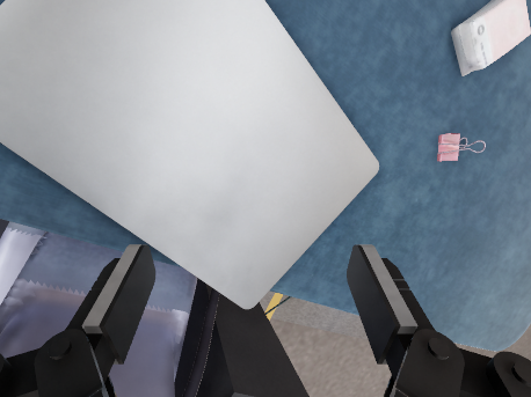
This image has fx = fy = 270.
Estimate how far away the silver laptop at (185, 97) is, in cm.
21.4
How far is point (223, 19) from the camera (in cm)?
20.7
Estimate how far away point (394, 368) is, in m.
0.082
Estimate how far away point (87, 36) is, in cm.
18.4
